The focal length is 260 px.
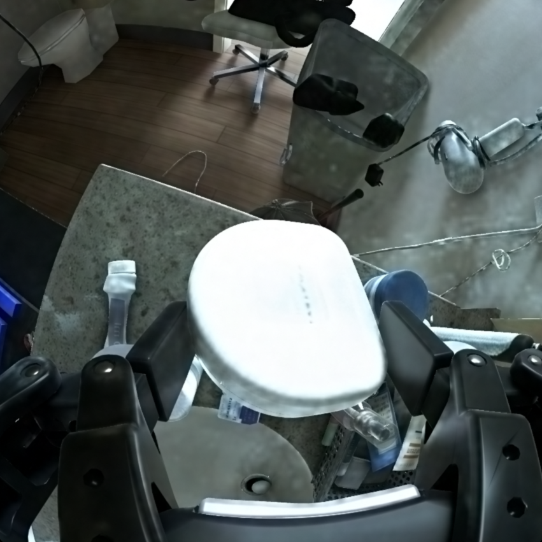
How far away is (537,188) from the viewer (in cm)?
22.9

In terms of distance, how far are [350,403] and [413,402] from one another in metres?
0.020

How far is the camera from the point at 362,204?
927mm

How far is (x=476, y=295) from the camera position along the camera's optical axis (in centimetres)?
31.8

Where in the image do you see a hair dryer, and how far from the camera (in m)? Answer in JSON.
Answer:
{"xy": [454, 156], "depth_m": 0.355}

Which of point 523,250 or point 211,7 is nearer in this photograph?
point 523,250

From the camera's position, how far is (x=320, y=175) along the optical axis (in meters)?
1.021

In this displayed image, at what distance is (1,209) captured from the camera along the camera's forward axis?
0.332 meters

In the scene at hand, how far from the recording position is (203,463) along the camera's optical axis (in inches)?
14.98

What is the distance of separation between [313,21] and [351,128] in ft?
1.741

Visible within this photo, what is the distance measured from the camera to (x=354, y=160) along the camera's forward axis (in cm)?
77.6

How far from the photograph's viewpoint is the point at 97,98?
3.750ft

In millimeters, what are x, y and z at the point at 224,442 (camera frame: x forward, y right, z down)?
(390, -81, 300)

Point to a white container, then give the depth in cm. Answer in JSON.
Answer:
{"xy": [304, 289], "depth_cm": 8.9}

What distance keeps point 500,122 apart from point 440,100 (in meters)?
0.305

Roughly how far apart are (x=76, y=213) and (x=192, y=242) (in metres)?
0.161

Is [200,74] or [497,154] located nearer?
[497,154]

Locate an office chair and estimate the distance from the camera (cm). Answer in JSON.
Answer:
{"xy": [260, 28], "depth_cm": 78.3}

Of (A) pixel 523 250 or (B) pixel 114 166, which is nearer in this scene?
(A) pixel 523 250

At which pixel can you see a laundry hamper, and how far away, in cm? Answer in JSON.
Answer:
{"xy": [355, 87], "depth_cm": 59.8}

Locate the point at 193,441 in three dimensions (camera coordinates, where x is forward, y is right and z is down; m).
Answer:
(0.376, -0.133, 0.292)

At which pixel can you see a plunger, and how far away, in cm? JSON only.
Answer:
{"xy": [319, 213], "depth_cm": 117.1}
